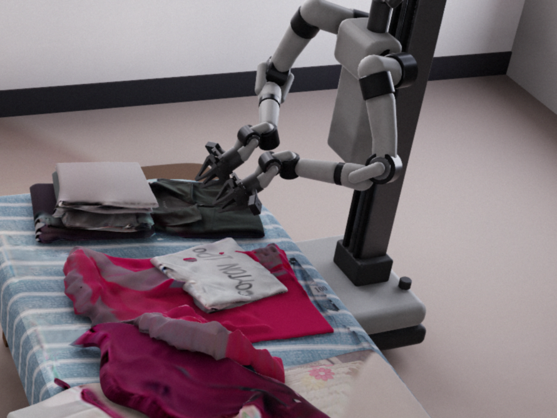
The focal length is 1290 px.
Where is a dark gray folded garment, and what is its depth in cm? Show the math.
Position in the image: (144, 219)
Edges: (62, 220), (153, 221)
Size in the image = sqrt((153 - 62)^2 + (221 - 220)^2) = 91 px
Physical size: about 26.2 cm
Depth = focal length * physical size / size in the image = 1290 * 26.2 / 91 = 371.4 cm
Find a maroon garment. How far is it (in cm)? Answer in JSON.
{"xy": [232, 393], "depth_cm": 304.2}
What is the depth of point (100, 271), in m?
3.502
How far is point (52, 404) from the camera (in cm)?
305.5
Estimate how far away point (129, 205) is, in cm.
367.4
